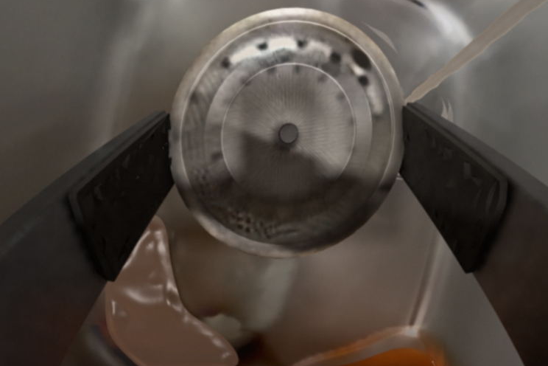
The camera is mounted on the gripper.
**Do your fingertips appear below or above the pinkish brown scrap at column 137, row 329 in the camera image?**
Above.

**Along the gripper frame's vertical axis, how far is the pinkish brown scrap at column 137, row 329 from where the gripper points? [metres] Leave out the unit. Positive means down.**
0.201

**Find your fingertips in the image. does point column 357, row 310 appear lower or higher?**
Lower.

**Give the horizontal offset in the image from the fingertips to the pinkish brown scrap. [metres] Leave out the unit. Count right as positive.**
-0.127

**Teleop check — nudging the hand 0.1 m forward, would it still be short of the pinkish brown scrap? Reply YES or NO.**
NO.

